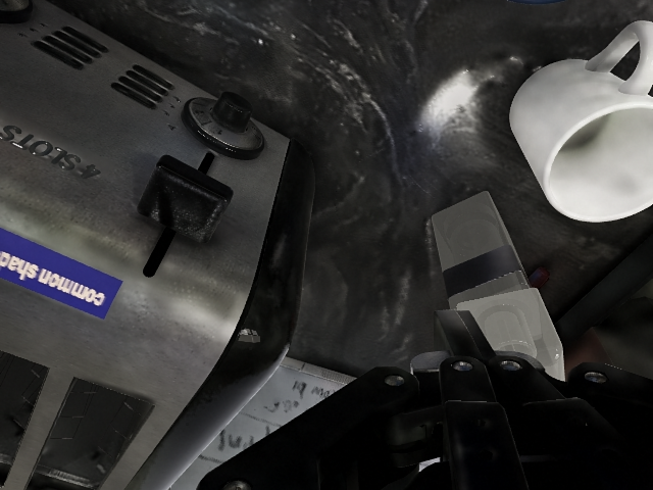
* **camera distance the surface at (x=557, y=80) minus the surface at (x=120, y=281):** 93 mm
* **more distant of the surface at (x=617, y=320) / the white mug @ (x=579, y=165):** the surface at (x=617, y=320)
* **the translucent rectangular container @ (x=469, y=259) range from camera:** 306 mm
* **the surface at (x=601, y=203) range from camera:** 274 mm
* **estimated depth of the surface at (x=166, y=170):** 180 mm
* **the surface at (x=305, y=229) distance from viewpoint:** 275 mm
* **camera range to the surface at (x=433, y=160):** 339 mm
